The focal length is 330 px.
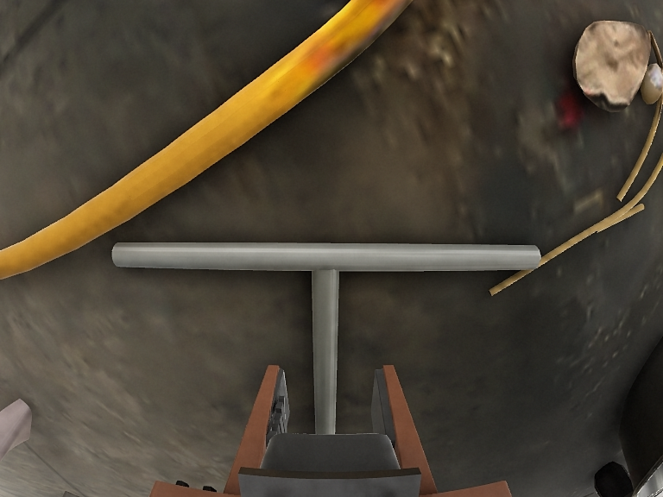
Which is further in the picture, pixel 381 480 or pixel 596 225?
pixel 596 225

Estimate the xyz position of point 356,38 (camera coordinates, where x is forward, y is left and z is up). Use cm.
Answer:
(8.7, -0.8, 6.3)

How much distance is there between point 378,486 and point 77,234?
0.134 metres

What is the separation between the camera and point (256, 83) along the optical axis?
0.303 feet

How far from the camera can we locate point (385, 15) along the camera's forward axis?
0.084 m

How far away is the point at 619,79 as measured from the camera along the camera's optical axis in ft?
0.298

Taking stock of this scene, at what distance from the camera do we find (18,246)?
11.2 centimetres

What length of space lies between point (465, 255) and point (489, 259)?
1.0cm

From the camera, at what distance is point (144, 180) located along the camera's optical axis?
0.101 metres

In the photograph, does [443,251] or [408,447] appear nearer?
[408,447]

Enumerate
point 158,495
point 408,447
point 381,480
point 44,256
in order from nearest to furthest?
point 381,480 < point 158,495 < point 408,447 < point 44,256

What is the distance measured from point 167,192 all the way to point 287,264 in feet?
0.165

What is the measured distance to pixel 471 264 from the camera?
118 millimetres

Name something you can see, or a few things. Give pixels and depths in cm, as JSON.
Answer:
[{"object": "yellow hose", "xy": [338, 49], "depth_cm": 8.8}, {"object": "dry twigs", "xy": [655, 84], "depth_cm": 9.1}]

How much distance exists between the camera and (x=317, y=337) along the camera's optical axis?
130 mm

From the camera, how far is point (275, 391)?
112 mm

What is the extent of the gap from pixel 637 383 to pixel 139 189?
322mm

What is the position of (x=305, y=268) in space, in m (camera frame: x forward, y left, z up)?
(0.119, 0.009, -0.007)
